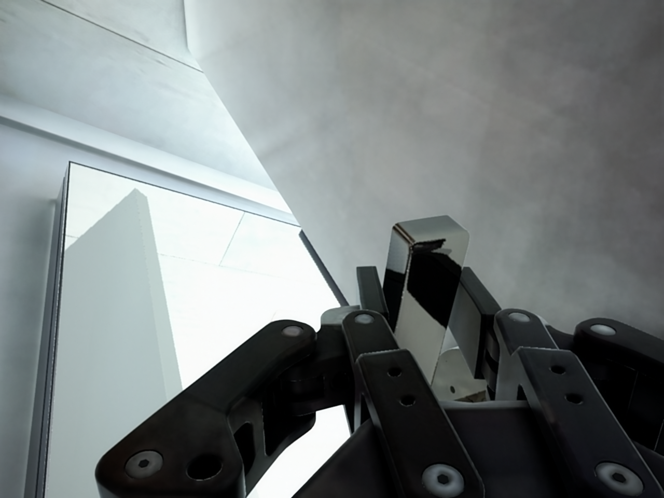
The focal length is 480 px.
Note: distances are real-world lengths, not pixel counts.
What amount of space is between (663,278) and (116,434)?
37.4 cm

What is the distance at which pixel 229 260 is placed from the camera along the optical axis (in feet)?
2.204

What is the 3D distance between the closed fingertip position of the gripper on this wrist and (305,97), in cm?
25.6

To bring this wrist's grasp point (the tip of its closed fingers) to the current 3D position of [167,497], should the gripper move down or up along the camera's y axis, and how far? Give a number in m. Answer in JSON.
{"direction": "down", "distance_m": 0.022}

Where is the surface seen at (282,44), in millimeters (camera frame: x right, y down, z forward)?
(-43, -176, 415)

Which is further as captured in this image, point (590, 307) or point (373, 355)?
point (590, 307)

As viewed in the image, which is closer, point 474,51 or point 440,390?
point 474,51

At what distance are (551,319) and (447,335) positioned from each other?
0.072 metres

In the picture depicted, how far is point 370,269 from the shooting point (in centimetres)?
16.2

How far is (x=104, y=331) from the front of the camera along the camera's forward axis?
45.0cm

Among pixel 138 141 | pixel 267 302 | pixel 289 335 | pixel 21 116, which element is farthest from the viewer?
pixel 138 141

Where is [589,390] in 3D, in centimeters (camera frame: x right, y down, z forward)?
(4.8, 2.6, 8.9)

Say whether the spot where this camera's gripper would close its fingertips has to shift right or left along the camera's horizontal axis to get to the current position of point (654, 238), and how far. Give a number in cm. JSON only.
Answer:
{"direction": "right", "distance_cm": 6.4}

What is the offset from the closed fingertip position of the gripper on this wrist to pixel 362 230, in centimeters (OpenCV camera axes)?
(-0.8, -2.8, 15.1)

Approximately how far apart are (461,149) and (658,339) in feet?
0.392

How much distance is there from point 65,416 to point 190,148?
2.626ft

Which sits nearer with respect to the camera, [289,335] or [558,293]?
[289,335]

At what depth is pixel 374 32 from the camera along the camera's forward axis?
26.7 cm

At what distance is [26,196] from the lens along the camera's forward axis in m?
0.687

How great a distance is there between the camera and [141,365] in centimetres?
43.8

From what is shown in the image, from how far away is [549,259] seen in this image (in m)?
0.175

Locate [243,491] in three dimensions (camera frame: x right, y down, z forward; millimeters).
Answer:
(-15, 40, 79)

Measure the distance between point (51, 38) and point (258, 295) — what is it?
0.639 metres

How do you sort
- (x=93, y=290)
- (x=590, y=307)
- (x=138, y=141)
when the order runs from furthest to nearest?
(x=138, y=141), (x=93, y=290), (x=590, y=307)

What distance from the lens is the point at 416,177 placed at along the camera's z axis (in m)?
0.250

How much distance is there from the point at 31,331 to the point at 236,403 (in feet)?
1.653

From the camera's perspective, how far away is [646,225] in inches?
5.48
